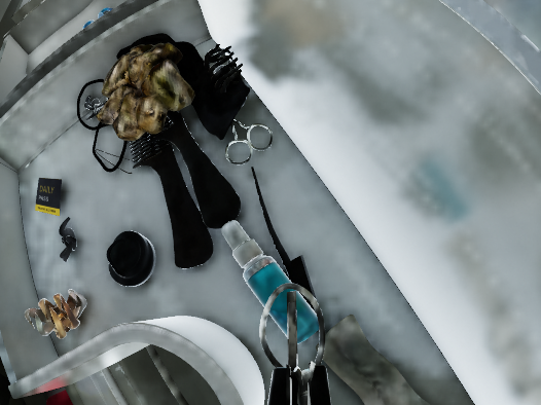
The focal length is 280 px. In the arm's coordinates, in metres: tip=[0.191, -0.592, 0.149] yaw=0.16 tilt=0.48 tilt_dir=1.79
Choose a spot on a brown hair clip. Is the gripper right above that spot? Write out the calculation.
Brown hair clip: pixel (52, 313)
Going straight down, the gripper lands at: (302, 337)
Gap right in the image ≈ -0.218 m
Gap up in the image ≈ -0.005 m (as if seen from straight overhead; perspective puts the point's pixel above the landing spot)
Image right, in the arm's axes = (cos(yaw), sin(yaw)) = (cos(0.16), sin(0.16)) = (0.987, 0.159)
Image up, in the arm's axes = (-sin(yaw), cos(yaw)) = (-0.159, 0.987)
Move = gap right * image right + gap up * image up = -0.218 * (0.987, 0.159) + (-0.005) * (-0.159, 0.987) = (-0.214, -0.040) m
Target = tip + move = (0.191, -0.592) + (-0.214, -0.040) = (-0.023, -0.632) m
Length of the move = sqrt((-0.214)^2 + (-0.040)^2) = 0.218 m
Lined up (within 0.02 m)? 0.218 >= 0.02, so no
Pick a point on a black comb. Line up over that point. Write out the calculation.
Black comb: pixel (224, 208)
Going straight down, the gripper lands at: (302, 337)
Gap right in the image ≈ -0.062 m
Gap up in the image ≈ 0.101 m
Image right, in the arm's axes = (cos(yaw), sin(yaw)) = (cos(0.16), sin(0.16)) = (0.987, 0.159)
Image up, in the arm's axes = (-sin(yaw), cos(yaw)) = (-0.159, 0.987)
Move = gap right * image right + gap up * image up = -0.062 * (0.987, 0.159) + 0.101 * (-0.159, 0.987) = (-0.077, 0.090) m
Target = tip + move = (0.191, -0.592) + (-0.077, 0.090) = (0.114, -0.502) m
Length of the move = sqrt((-0.077)^2 + 0.090^2) = 0.118 m
Lined up already (within 0.02 m)? 0.118 >= 0.02, so no
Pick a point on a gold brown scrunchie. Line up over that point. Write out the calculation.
Gold brown scrunchie: pixel (137, 95)
Going straight down, the gripper lands at: (302, 337)
Gap right in the image ≈ -0.156 m
Gap up in the image ≈ 0.203 m
Image right, in the arm's axes = (cos(yaw), sin(yaw)) = (cos(0.16), sin(0.16)) = (0.987, 0.159)
Image up, in the arm's axes = (-sin(yaw), cos(yaw)) = (-0.159, 0.987)
Move = gap right * image right + gap up * image up = -0.156 * (0.987, 0.159) + 0.203 * (-0.159, 0.987) = (-0.186, 0.176) m
Target = tip + move = (0.191, -0.592) + (-0.186, 0.176) = (0.005, -0.416) m
Length of the move = sqrt((-0.186)^2 + 0.176^2) = 0.256 m
Lined up already (within 0.02 m)? 0.256 >= 0.02, so no
